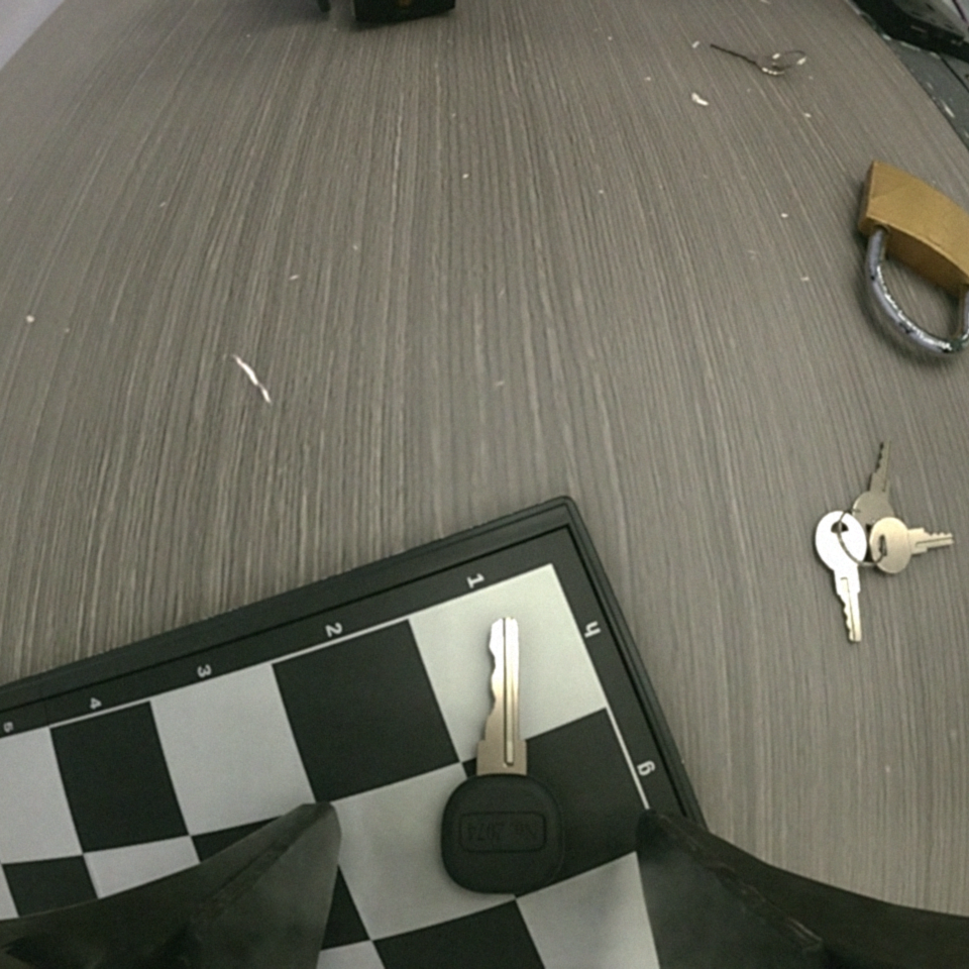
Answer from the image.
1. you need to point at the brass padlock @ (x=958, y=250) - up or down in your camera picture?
up
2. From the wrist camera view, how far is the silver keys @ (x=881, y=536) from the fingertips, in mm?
145 mm
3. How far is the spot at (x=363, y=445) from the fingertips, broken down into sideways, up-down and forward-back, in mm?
left: 36 mm, up: 29 mm and forward: 100 mm
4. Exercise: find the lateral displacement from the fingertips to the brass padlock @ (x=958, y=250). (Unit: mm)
right: 201 mm
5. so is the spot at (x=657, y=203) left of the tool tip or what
no
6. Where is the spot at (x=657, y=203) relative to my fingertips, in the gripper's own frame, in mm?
right: 66 mm, up: 99 mm and forward: 176 mm
